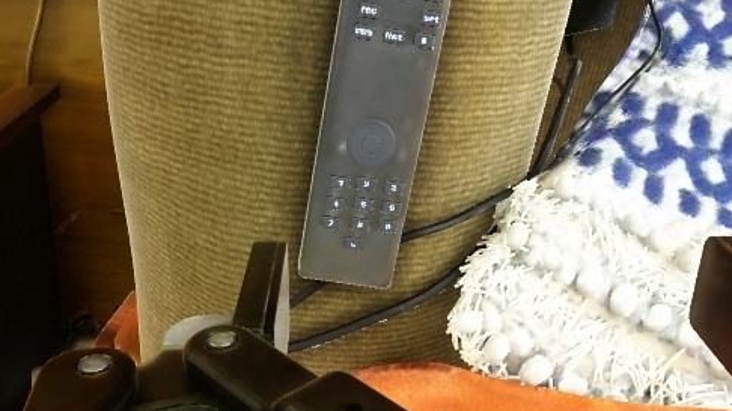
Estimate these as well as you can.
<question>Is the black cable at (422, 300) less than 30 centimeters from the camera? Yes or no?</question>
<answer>no</answer>
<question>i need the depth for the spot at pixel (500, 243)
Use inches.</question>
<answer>15.4 inches.</answer>
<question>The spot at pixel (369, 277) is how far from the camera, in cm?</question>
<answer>The camera is 35.8 centimeters from the spot at pixel (369, 277).</answer>
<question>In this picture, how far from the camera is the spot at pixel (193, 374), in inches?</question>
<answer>The spot at pixel (193, 374) sits about 4.4 inches away.</answer>
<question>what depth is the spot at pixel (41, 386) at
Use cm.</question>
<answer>Maybe 10.4 centimeters.</answer>
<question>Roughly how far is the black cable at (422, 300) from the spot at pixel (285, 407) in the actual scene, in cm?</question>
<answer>Somewhere around 28.6 centimeters.</answer>
